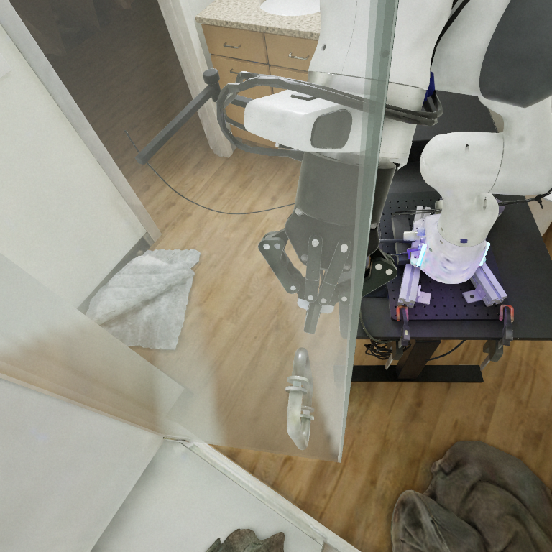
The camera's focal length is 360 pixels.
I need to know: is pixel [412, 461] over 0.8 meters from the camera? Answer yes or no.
yes
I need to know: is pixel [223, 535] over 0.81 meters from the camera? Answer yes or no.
yes
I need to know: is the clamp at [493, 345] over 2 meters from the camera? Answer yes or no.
no
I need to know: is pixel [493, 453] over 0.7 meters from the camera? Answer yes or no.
yes
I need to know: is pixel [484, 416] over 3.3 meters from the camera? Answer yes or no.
no
